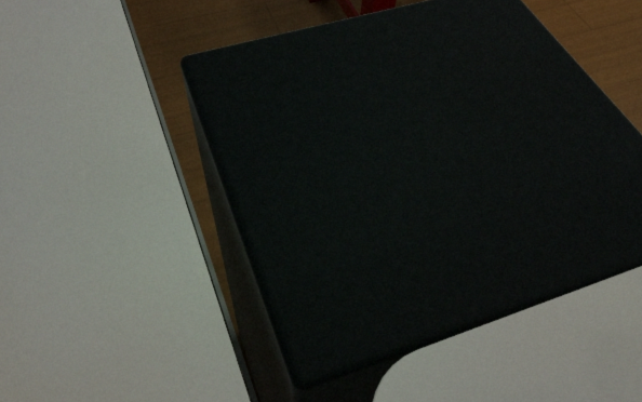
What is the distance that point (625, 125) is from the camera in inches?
21.08

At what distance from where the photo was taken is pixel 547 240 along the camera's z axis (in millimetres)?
466

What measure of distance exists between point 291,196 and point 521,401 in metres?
0.283

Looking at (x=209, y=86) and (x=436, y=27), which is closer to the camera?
(x=209, y=86)

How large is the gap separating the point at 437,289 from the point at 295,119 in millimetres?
190

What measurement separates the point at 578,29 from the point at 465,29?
1072 mm

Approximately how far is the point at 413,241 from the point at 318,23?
1.171 metres

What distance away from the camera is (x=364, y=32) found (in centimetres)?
60.4

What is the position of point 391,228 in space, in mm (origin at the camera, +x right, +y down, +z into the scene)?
(52, 20, 471)

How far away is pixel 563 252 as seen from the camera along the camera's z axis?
460mm

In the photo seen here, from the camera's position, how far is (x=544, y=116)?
0.541 metres

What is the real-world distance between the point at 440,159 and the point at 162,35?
3.804 ft

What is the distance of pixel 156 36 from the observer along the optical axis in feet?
4.940

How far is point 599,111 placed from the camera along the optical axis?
54.5 centimetres

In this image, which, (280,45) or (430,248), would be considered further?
(280,45)

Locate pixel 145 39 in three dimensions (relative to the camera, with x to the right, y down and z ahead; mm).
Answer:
(-413, -380, 1498)

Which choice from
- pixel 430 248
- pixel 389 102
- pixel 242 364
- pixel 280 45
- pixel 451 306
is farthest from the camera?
pixel 242 364

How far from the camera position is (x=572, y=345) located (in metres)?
0.247

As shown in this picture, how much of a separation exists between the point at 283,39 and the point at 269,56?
0.089ft

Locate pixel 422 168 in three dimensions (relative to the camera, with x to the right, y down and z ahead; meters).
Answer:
(0.080, -0.026, 0.506)

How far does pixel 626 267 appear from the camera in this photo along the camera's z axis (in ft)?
1.491

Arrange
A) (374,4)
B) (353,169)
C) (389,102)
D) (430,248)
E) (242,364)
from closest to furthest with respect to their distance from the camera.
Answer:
(430,248) → (353,169) → (389,102) → (242,364) → (374,4)
